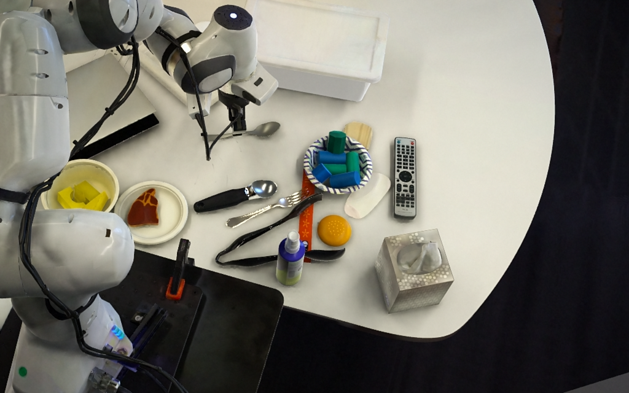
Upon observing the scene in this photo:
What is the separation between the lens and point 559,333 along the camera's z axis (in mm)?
2333

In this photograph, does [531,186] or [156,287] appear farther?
[531,186]

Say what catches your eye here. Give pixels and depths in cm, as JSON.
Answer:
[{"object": "blue block", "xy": [343, 180], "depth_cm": 160.3}, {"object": "silver spoon", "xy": [268, 131], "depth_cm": 169.9}, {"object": "white elongated slab", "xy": [362, 203], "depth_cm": 163.4}, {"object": "toy steak", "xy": [145, 208], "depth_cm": 157.1}, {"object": "remote control", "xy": [408, 204], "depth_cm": 161.9}, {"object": "tissue box", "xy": [424, 258], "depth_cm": 140.1}]

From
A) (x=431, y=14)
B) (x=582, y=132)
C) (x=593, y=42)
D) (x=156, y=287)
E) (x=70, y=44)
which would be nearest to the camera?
(x=70, y=44)

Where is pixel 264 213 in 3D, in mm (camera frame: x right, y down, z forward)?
(-107, 36, 1606)

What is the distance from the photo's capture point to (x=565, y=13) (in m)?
2.98

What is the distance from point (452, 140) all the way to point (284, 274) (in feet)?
1.77

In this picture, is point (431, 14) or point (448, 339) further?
point (448, 339)

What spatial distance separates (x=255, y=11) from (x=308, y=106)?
247 millimetres

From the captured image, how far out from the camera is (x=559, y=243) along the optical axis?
2484mm

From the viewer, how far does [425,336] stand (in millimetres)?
1504

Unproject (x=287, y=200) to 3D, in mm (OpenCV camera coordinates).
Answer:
(-59, 9, 1622)

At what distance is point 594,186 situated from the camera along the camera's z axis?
2603 mm

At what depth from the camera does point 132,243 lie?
3.156 feet

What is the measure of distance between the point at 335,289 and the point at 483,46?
76.5cm

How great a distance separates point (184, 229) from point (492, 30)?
3.085ft

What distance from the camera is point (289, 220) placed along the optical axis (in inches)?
63.12

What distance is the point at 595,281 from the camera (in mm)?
2428
